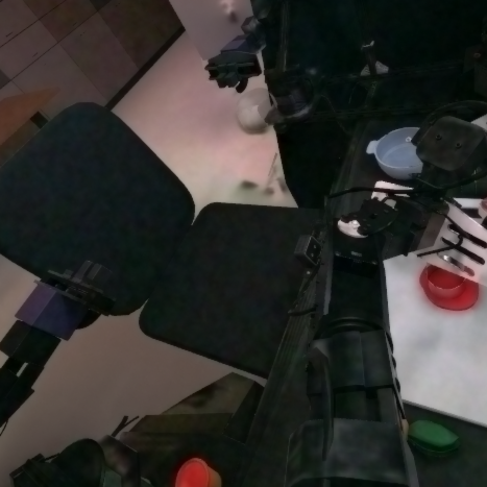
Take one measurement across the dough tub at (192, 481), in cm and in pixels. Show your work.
True size ≈ 8.3 cm
Opposite edges: (176, 481), (222, 481)
Size in the image = 222 - 176 = 46 px
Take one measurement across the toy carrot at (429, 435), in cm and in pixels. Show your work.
True size ≈ 3.7 cm
Opposite edges: (423, 452), (435, 423)
Size in the image = √((435 - 423)² + (452 - 423)²) = 31 px
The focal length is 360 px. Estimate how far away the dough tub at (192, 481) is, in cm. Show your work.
Distance from the camera = focal length · true size / size in the image = 360 · 8.3 / 46 = 65.0 cm
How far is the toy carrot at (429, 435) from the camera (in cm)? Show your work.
Distance from the camera = focal length · true size / size in the image = 360 · 3.7 / 31 = 43.0 cm
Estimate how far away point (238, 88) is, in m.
0.81
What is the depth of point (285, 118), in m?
1.03
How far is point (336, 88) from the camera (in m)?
1.16
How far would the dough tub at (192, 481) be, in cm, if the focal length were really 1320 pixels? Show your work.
Distance from the camera = focal length · true size / size in the image = 1320 · 8.3 / 46 = 238.2 cm
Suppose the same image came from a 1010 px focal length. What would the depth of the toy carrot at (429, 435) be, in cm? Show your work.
Distance from the camera = focal length · true size / size in the image = 1010 · 3.7 / 31 = 120.5 cm
